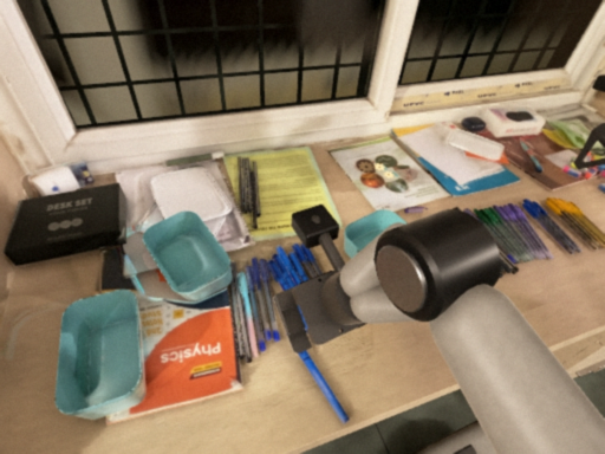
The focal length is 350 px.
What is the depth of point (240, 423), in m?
0.44
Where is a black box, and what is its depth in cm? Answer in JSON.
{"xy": [96, 228], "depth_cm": 59.1}
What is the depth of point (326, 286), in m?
0.36
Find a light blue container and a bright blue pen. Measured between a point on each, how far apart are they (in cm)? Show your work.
Light blue container: at (210, 267), depth ≈ 58.2 cm
Bright blue pen: at (329, 391), depth ≈ 46.3 cm
Gap in the image plane ≈ 24.0 cm
Depth gap = 58.2 - 46.3 = 11.9 cm
Straight-line distance = √(gap in the image plane² + depth gap²) = √(24.0² + 11.9²) = 26.8 cm
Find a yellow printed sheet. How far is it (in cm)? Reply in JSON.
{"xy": [296, 175], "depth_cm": 78.7}
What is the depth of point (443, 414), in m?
1.16
